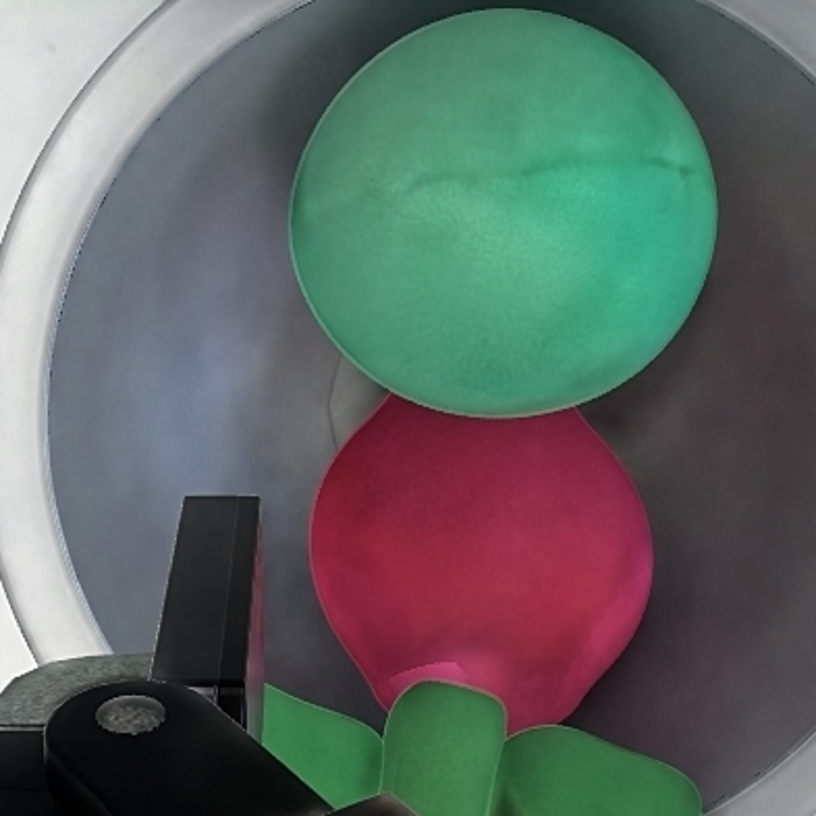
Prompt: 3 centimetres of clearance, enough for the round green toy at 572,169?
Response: Nope

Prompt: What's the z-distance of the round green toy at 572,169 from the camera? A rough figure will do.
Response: 0.26 metres

